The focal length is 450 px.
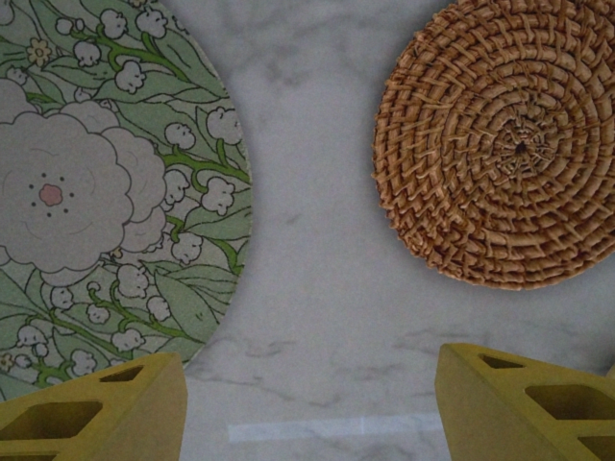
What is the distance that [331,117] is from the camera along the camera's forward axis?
0.533 feet

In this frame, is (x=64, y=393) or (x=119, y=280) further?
(x=119, y=280)

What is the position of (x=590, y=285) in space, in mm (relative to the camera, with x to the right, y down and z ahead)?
(112, 22, 177)

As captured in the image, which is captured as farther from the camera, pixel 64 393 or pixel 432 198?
pixel 432 198

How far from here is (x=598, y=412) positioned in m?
0.066

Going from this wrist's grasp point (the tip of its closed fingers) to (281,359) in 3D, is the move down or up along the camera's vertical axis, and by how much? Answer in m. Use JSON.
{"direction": "down", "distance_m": 0.025}

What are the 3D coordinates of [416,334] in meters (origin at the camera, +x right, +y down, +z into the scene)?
(0.044, 0.042, 0.180)

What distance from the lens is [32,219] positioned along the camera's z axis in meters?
0.166

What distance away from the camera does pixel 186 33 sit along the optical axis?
15.4 centimetres

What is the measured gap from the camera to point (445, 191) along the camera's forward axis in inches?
6.42

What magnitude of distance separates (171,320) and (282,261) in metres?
0.049

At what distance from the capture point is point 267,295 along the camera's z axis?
6.93 inches

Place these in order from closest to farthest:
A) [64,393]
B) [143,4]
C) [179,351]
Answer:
[64,393] → [143,4] → [179,351]

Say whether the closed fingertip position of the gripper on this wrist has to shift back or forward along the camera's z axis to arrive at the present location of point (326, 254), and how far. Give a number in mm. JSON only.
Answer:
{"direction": "forward", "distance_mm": 78}

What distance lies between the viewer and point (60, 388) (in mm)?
71

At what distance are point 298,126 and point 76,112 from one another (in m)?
0.078

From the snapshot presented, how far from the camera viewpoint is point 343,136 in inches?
6.46

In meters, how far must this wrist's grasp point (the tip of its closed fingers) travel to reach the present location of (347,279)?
0.082

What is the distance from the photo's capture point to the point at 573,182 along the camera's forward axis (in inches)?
6.44

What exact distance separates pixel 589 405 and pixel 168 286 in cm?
14.2

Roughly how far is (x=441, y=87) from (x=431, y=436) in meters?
0.141

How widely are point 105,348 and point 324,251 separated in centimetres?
9.4

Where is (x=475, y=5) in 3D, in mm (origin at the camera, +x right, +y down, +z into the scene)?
(56, -75, 149)

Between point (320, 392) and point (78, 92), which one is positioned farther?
point (320, 392)

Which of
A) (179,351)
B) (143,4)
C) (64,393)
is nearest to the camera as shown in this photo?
(64,393)

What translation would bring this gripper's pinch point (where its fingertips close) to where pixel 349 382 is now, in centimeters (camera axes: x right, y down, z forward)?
(1.7, 3.5, 8.9)
